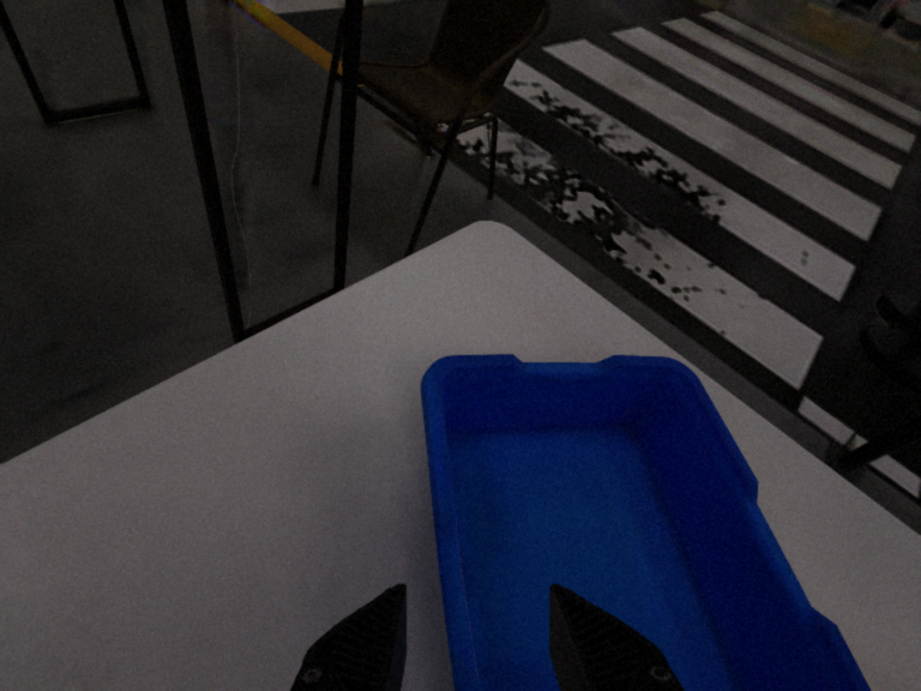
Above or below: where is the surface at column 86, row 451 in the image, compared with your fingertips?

Above

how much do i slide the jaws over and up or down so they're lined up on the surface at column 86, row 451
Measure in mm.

Left by 264 millimetres, up by 19 millimetres

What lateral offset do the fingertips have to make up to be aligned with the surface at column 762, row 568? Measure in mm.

Right by 200 millimetres

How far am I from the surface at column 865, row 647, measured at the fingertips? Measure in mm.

390 millimetres

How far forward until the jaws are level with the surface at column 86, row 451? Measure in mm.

154 millimetres

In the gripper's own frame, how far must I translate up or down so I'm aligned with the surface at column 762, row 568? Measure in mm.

Down by 60 millimetres

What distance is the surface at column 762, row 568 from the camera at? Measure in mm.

328 millimetres

